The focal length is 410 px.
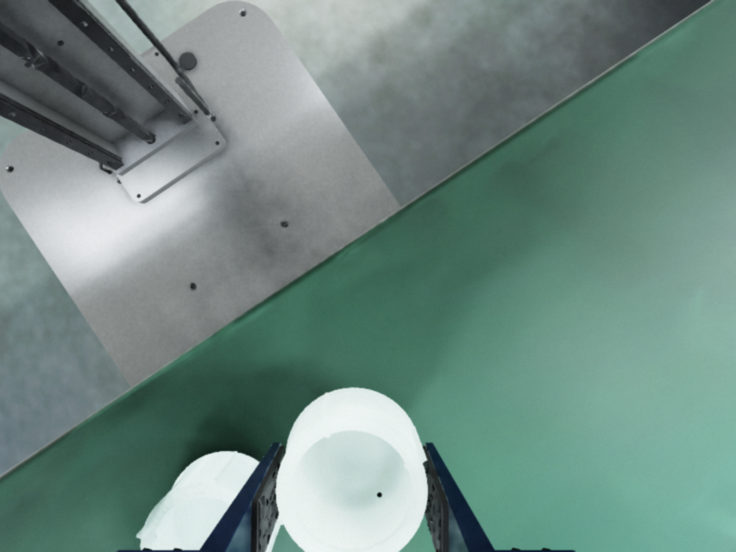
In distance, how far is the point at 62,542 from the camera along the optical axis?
0.245m

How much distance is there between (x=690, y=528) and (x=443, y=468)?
0.655ft

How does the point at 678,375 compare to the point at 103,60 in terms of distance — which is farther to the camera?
the point at 103,60

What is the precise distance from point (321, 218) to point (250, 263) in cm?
13.4

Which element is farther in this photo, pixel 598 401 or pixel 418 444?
pixel 598 401

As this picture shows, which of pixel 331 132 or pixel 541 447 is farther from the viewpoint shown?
pixel 331 132

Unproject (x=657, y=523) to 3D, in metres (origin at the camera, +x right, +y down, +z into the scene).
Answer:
(0.174, 0.150, 0.252)

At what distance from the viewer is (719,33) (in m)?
0.260

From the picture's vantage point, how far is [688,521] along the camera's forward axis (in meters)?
0.252

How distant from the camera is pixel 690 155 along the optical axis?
0.846ft

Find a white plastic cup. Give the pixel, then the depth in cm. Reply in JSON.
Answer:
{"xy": [356, 486], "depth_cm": 20.2}

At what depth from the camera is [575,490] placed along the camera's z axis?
0.824ft

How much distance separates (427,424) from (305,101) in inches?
22.50

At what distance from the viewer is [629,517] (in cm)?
25.1

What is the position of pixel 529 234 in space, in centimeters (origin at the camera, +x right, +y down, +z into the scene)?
(9.9, -2.6, 25.5)

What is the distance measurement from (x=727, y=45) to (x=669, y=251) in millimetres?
134

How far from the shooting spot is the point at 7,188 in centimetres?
65.1

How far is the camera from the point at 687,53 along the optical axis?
260 mm
